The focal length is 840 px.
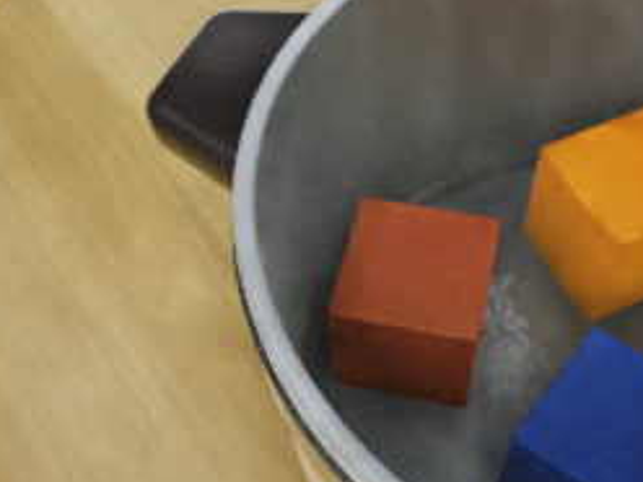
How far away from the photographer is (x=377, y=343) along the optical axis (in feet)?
0.464

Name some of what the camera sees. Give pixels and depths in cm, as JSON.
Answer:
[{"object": "blue block", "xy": [633, 431], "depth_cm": 12.2}, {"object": "red block", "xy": [385, 330], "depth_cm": 13.7}]

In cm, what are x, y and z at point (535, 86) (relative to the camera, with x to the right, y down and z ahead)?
(4.4, -3.1, 17.7)

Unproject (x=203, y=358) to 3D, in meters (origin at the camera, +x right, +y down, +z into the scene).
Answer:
(-0.024, 0.024, 0.167)

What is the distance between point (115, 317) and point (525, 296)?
8.4 centimetres

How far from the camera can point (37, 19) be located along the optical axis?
23.3 centimetres

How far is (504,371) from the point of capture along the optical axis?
6.20 inches

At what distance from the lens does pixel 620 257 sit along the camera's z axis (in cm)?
14.6

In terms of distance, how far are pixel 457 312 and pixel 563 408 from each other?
0.023 meters

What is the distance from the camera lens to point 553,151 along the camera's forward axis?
0.156m

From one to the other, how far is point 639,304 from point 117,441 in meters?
0.105

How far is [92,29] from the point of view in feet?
0.752

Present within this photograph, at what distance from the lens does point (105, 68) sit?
22.0 cm

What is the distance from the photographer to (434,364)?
0.467 ft
